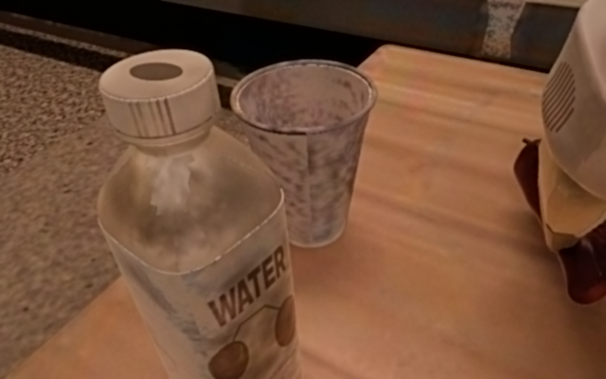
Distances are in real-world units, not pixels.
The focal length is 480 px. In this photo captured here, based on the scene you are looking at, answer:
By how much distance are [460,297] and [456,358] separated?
0.05 m

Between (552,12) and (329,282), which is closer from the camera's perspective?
(329,282)

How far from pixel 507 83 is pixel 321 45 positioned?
0.88 meters

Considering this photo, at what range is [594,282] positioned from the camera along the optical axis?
0.27m

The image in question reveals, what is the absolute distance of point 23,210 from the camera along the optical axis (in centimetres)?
114.6

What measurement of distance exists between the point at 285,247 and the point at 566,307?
231 mm

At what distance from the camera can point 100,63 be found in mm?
1780

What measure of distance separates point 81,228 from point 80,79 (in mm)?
822

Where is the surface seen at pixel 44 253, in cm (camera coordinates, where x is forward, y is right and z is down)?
(103.0, -55.7, 13.8)

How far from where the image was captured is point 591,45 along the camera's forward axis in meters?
0.19

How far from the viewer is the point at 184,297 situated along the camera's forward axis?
162 mm

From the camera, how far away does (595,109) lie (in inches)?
7.16

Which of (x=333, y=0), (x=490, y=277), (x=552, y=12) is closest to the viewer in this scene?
(x=490, y=277)

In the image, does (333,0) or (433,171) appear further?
(333,0)

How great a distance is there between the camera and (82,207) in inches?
44.92

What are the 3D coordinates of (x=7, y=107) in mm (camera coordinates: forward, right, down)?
(1556, -964, -267)

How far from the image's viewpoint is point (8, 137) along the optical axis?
4.623 ft
